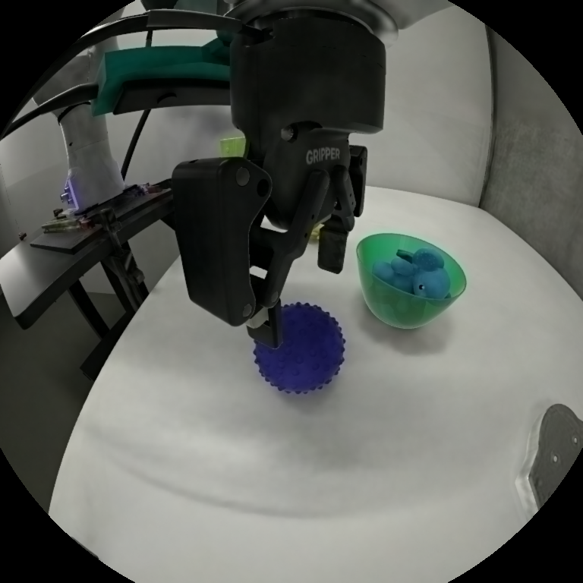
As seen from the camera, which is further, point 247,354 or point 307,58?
point 247,354

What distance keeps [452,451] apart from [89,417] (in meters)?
0.40

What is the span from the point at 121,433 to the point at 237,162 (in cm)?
27.0

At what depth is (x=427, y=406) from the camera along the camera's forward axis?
0.19 meters

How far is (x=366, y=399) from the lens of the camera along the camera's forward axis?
0.675 feet

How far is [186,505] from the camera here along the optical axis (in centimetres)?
11.9

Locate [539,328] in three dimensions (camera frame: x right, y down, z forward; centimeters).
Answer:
(48.4, 7.2, 24.9)

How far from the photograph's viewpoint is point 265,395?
0.21m

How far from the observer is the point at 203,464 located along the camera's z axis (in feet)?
0.50

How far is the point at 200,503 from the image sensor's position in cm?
12.2

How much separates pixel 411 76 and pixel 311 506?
1.25 metres

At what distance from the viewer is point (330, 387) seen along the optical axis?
0.719ft

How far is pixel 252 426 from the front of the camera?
0.612 feet

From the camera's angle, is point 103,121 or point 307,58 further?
point 103,121

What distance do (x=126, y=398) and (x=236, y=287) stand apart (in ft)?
0.80

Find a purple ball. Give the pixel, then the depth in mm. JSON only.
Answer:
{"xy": [324, 345], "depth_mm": 173}

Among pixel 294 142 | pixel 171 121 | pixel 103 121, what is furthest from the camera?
pixel 171 121

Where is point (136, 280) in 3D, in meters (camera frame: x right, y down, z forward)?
(-0.260, -0.018, 0.320)
